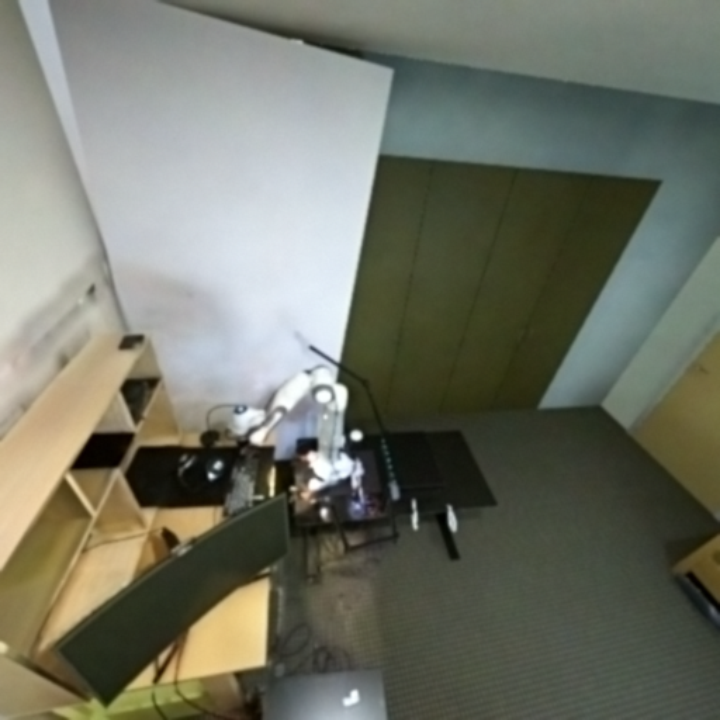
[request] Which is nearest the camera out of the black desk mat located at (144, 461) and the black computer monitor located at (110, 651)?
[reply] The black computer monitor.
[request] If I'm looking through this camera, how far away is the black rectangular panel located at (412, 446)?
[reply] Around 6.9 ft.
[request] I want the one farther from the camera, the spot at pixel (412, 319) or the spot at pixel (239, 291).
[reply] The spot at pixel (412, 319).
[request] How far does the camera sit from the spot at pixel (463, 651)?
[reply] Around 6.6 ft.
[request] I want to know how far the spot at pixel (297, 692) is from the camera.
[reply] Around 4.8 ft.
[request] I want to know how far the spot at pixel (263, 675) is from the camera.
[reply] Around 6.0 ft.
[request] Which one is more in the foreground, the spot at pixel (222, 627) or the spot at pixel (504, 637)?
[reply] The spot at pixel (222, 627).
